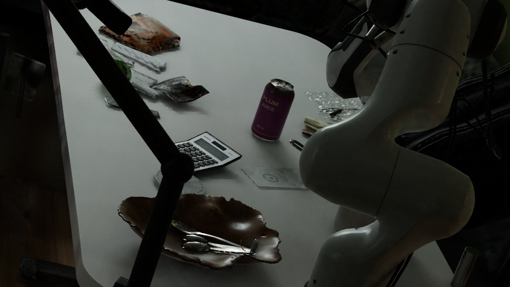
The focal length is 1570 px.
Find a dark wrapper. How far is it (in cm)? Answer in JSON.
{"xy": [185, 89], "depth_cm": 338.9}
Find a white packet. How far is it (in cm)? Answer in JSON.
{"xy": [155, 65], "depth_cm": 350.8}
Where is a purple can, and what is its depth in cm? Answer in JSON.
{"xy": [282, 98], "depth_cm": 329.1}
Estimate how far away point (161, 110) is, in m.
3.302
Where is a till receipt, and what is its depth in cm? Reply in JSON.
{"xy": [260, 174], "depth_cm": 316.3}
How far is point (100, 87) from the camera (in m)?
3.309
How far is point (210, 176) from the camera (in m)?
3.083
